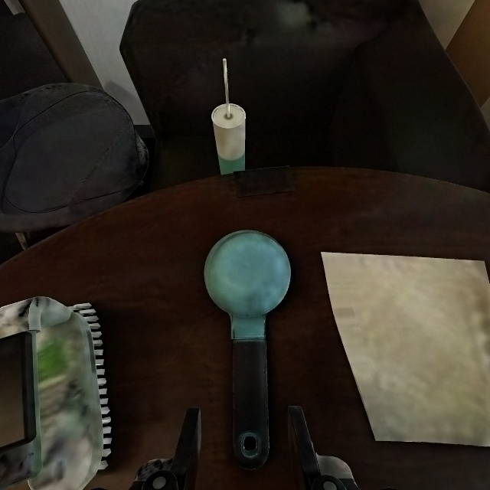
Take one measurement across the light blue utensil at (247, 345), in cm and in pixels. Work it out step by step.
Real size ≈ 13.9 cm
Opposite edges: (247, 230), (247, 469)
Size in pixels = 469 − 230 = 239 px
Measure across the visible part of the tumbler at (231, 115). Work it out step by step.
Real size ≈ 8.9 cm
Opposite edges: (212, 118), (244, 113)
Size in pixels = √((244 − 212)² + (118 − 113)²) = 32 px
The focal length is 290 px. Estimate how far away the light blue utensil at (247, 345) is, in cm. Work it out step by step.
Distance from the camera = focal length × real size / size in pixels = 290 × 13.9 / 239 = 16.9 cm
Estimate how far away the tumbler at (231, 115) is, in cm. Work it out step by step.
Distance from the camera = focal length × real size / size in pixels = 290 × 8.9 / 32 = 80.7 cm
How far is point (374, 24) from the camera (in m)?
0.93
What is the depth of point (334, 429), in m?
0.18
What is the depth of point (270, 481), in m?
0.17
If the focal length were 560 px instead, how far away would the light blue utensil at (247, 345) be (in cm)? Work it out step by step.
Distance from the camera = focal length × real size / size in pixels = 560 × 13.9 / 239 = 32.6 cm
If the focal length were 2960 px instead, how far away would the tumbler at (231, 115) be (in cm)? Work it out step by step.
Distance from the camera = focal length × real size / size in pixels = 2960 × 8.9 / 32 = 823.2 cm
